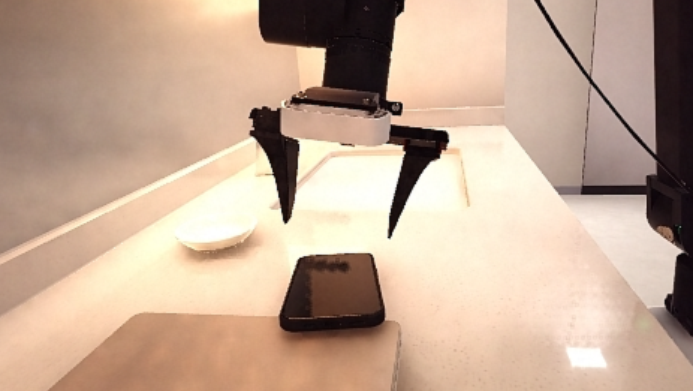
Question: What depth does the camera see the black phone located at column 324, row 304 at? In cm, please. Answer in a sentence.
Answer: Along the camera's viewing axis, the black phone located at column 324, row 304 is 35.9 cm out.

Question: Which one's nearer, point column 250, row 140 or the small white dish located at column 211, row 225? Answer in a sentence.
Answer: In this photo, of point column 250, row 140 and the small white dish located at column 211, row 225, the one closer to the camera is the small white dish located at column 211, row 225.

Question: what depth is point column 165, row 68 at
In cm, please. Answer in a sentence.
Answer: The distance from the camera to point column 165, row 68 is 71.9 cm.

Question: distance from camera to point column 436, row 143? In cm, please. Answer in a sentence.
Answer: Seen from the camera, point column 436, row 143 lies at a depth of 37.3 cm.

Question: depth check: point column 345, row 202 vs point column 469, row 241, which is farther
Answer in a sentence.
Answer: Of point column 345, row 202 and point column 469, row 241, the one farther from the camera is point column 345, row 202.

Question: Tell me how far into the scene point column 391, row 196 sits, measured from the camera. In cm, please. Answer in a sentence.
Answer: The range from the camera to point column 391, row 196 is 77.0 cm.

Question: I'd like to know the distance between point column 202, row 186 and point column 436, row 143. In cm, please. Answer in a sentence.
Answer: The straight-line distance between point column 202, row 186 and point column 436, row 143 is 54.1 cm.

